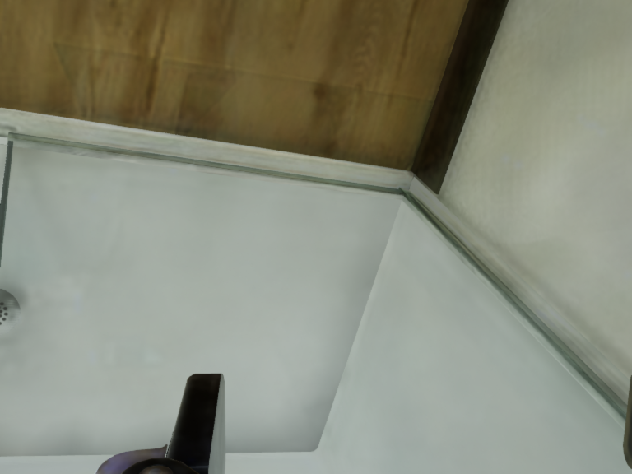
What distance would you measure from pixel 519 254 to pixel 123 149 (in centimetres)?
69.0

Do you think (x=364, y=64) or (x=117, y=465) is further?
(x=364, y=64)

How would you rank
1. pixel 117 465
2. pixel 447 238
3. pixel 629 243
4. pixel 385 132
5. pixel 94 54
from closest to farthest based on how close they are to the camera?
pixel 117 465 < pixel 629 243 < pixel 94 54 < pixel 447 238 < pixel 385 132

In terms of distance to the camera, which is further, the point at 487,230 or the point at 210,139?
the point at 210,139

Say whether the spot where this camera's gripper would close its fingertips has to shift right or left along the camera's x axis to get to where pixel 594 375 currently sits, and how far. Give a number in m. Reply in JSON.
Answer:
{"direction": "right", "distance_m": 0.349}

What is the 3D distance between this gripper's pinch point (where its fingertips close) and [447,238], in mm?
1170

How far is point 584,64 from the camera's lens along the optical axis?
1080 millimetres

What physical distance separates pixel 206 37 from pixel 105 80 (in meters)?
0.18

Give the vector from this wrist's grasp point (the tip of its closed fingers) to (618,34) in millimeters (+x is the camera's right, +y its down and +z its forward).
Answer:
(396, -314, 854)

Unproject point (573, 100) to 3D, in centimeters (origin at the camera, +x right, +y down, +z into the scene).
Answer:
(38.1, -20.1, 109.3)

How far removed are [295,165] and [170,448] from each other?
129.7 cm

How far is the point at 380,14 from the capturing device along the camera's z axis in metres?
1.33

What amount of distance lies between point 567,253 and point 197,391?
101.0 cm

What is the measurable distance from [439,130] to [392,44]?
18.7 centimetres

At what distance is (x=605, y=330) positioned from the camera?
39.11 inches

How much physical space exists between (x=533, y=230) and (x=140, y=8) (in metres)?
0.72

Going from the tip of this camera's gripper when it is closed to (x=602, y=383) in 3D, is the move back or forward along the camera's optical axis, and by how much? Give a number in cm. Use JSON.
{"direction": "forward", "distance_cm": 80.4}

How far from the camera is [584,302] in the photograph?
3.390ft

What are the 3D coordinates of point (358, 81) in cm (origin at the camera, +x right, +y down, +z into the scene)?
(7.9, -28.9, 137.8)

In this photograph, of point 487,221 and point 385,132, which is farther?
point 385,132

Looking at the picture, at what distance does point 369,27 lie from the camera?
133.5cm

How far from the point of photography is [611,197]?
3.305 feet

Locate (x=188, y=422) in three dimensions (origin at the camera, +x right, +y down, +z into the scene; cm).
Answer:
(-2.2, 3.3, 13.0)

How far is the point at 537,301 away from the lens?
1.12 metres

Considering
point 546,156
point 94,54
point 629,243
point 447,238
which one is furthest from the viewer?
point 447,238

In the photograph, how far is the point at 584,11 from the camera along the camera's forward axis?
109.1 centimetres

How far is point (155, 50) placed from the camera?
1.24 m
